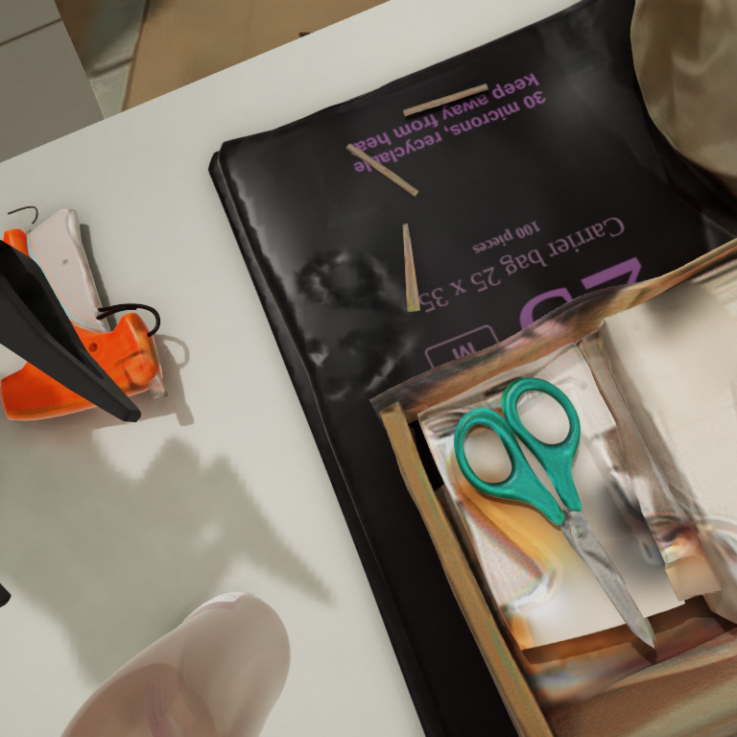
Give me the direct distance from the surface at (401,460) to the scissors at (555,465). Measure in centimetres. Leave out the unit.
7
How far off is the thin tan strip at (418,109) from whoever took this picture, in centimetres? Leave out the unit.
37
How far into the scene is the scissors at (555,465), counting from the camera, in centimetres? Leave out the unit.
29
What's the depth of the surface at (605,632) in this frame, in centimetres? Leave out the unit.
31
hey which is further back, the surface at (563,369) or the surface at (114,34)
surface at (114,34)
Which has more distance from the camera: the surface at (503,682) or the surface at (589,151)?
surface at (589,151)
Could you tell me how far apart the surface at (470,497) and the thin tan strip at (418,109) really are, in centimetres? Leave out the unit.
22
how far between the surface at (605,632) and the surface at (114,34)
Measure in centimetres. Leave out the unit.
58
